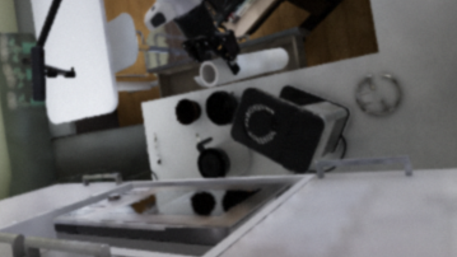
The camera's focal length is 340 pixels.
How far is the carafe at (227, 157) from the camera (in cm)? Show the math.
Actual span ≈ 20.3 cm
Endpoints: (198, 157), (249, 157)
Apparent span = 249 - 198 = 51 px
Distance = focal length × actual span / apparent span = 340 × 20.3 / 51 = 135.3 cm
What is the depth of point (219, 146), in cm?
130.3
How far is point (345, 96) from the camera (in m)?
1.172
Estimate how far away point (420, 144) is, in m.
1.061
